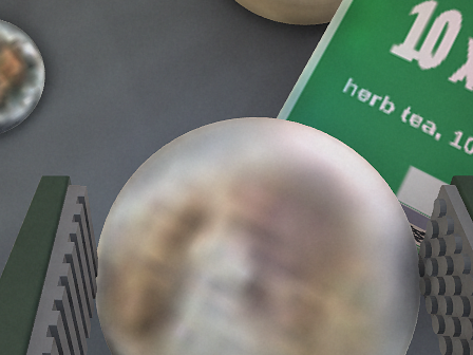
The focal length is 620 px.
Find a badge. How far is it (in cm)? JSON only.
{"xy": [199, 301], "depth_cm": 11.1}
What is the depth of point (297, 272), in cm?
11.1
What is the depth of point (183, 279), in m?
0.11
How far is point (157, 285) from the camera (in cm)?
11.2
